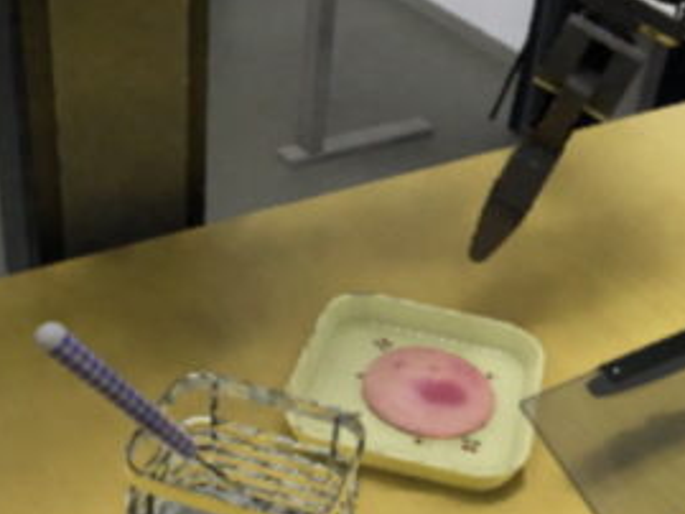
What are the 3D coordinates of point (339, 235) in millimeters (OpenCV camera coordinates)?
(-2, -17, 837)

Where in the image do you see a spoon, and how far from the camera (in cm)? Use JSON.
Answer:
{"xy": [123, 403], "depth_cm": 47.5}

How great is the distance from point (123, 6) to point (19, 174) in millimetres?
155

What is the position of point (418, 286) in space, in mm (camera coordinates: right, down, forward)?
(58, 22, 788)

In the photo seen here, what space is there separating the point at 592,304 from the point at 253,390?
355mm

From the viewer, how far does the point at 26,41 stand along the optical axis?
28.94 inches

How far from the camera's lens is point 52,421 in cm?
63.9

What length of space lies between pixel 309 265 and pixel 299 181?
1.510m

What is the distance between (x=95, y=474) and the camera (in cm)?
60.6

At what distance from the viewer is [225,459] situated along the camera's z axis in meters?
0.623

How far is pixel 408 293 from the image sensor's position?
30.64 inches

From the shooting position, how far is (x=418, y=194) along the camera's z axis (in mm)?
902

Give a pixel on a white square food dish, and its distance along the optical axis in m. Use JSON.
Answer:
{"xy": [365, 334], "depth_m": 0.728}

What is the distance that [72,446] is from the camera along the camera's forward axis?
24.51 inches

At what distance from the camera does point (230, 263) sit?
2.595ft

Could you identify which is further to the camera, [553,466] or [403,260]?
[403,260]

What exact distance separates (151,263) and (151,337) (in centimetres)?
8.7

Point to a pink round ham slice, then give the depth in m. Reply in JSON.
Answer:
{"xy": [457, 403], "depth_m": 0.671}
